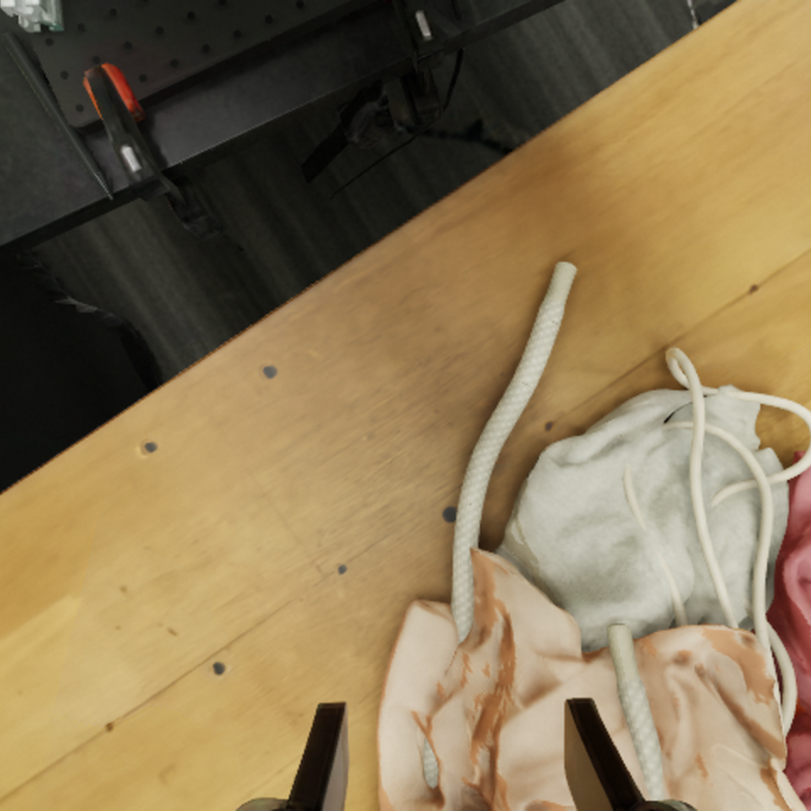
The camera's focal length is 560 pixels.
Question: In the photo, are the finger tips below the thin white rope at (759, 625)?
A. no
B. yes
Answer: B.

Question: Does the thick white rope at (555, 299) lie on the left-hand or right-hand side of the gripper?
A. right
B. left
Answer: A.

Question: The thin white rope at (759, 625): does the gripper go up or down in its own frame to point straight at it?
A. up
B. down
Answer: B.

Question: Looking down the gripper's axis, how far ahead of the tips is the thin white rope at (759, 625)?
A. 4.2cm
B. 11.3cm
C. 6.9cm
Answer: B.

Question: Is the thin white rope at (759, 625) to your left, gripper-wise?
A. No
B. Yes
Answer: A.

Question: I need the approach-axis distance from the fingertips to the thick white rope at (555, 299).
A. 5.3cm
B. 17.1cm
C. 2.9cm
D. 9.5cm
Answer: B.

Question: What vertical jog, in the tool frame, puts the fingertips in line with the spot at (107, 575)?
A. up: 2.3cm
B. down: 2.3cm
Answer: B.

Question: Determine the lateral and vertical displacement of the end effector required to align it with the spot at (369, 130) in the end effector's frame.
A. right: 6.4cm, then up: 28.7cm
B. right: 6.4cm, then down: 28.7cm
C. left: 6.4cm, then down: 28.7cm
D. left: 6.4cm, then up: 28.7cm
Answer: D.

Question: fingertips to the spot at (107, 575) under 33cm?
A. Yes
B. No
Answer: A.

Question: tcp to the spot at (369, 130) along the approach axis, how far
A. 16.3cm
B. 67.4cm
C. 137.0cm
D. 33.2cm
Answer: D.

